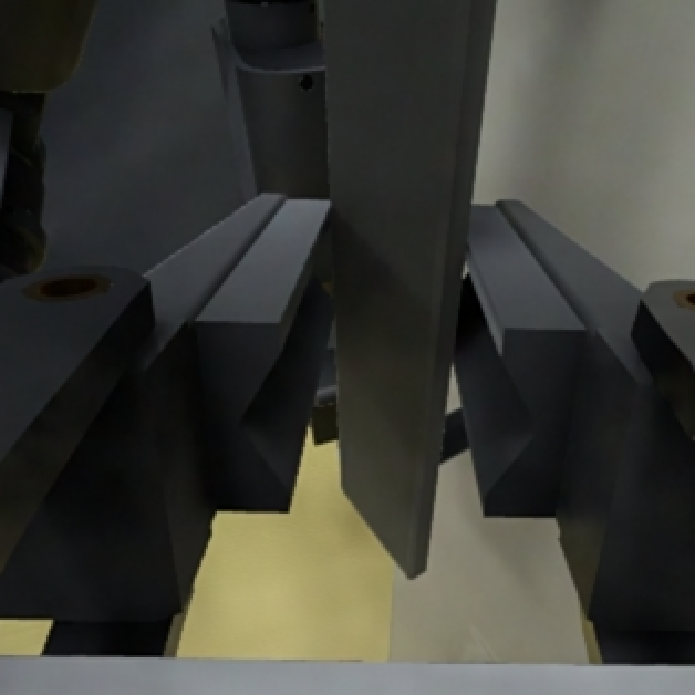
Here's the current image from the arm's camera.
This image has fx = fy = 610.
What depth would a depth sensor at the camera report for the spot at pixel [581, 105]? Give it in mm. Reply in plain English. The picture puts the spot at pixel [581, 105] at a depth of 91 mm.
Is the separation between the spot at pixel [651, 43] and the camera under 100 mm? yep
Guess how far the spot at pixel [669, 229] is from the lens. Give it in mm. Reply in plain English. As far as I can tell, the spot at pixel [669, 229] is 85 mm from the camera.
Does the spot at pixel [368, 211] sit beyond the 40 mm mark from the camera? yep
Please report the distance between the lens and the spot at pixel [476, 310]. Give it in mm. Reply in plain English. Along the camera's viewing axis, the spot at pixel [476, 310] is 92 mm out.
So how far away from us is the spot at pixel [600, 249] in this picture? Give it in mm. Reply in plain English. The spot at pixel [600, 249] sits 97 mm from the camera.
Where along the depth axis is the spot at pixel [468, 288], counting from the camera? Give it in mm. Reply in plain English. The camera depth at the spot at pixel [468, 288] is 102 mm.
